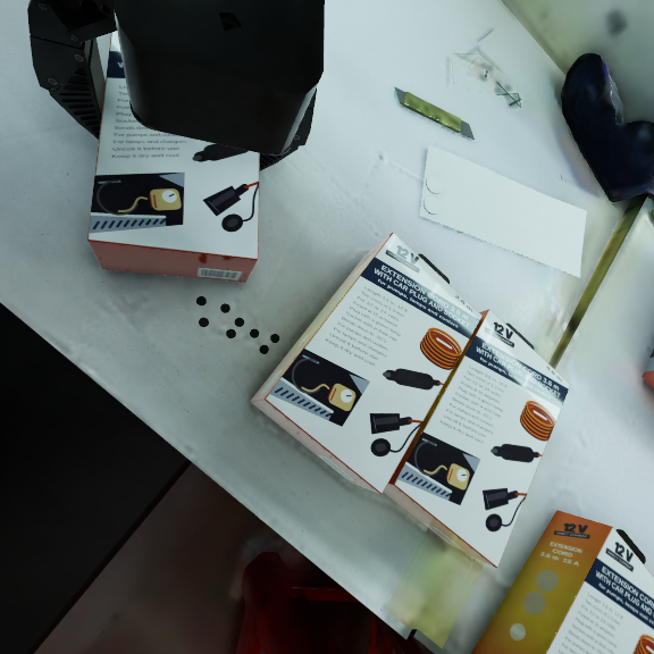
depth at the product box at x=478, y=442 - 28.6cm
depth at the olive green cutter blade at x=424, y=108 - 40.5cm
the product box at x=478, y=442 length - 16.7cm
